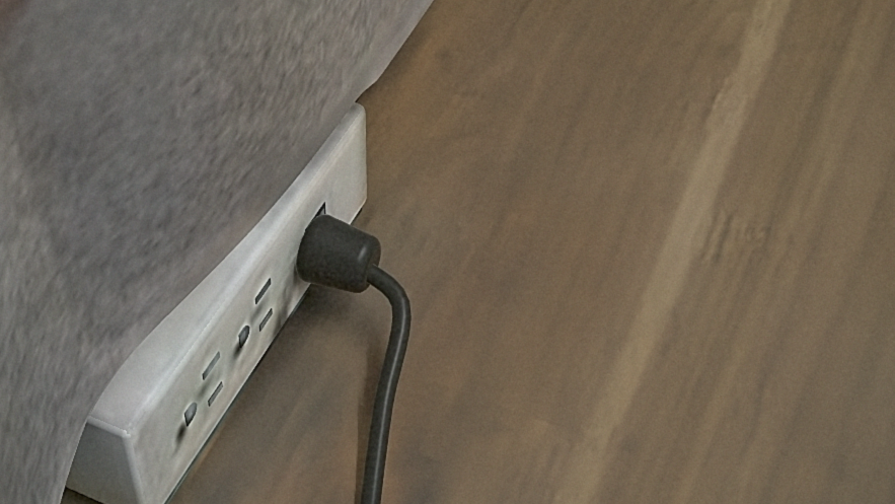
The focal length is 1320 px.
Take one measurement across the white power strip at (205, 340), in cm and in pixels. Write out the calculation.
Actual size ~ 14.4 cm
Edges: (99, 502), (361, 106)
Apparent size = sqrt((361 - 99)**2 + (502 - 106)**2) = 475 px
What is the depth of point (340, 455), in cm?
38.7
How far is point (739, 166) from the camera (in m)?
0.477
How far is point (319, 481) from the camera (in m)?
0.380
